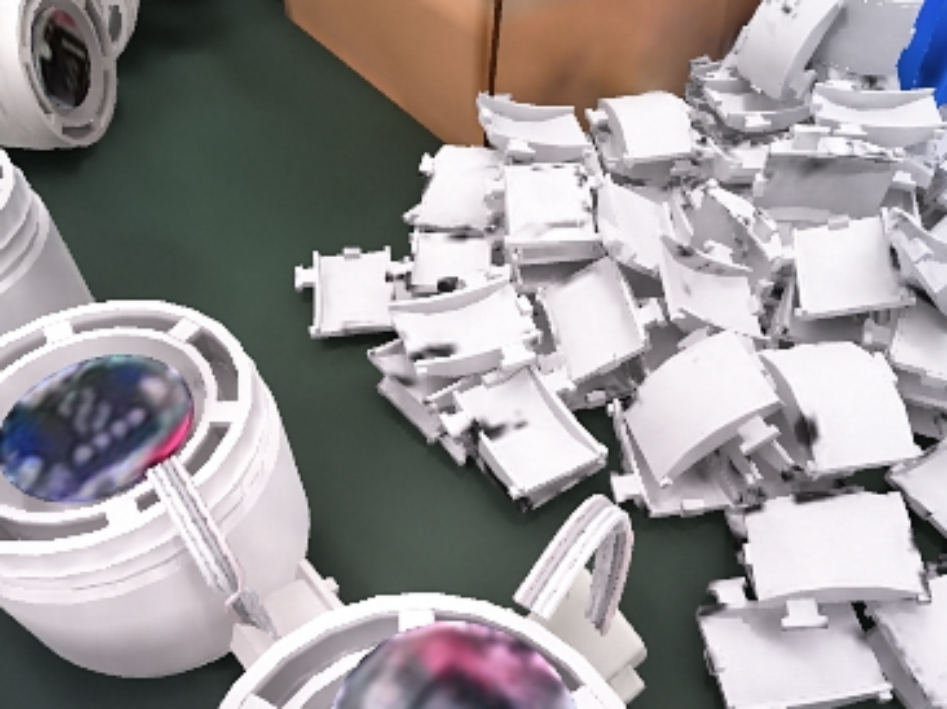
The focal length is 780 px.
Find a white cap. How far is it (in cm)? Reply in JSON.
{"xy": [588, 322], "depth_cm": 19.1}
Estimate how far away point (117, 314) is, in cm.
14.1
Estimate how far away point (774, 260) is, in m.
0.184
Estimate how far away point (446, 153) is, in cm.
22.5
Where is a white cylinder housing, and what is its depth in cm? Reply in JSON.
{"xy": [135, 555], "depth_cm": 11.5}
